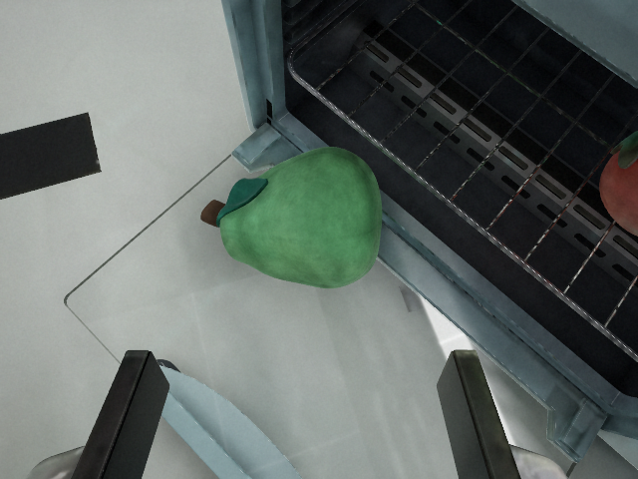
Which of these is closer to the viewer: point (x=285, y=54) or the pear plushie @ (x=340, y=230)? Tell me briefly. the pear plushie @ (x=340, y=230)
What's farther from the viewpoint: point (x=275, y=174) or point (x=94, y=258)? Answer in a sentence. Point (x=94, y=258) is the farther one.
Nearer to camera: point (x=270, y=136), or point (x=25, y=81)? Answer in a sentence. Point (x=270, y=136) is nearer the lens.
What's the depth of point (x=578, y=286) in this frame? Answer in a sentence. That's 8 inches.
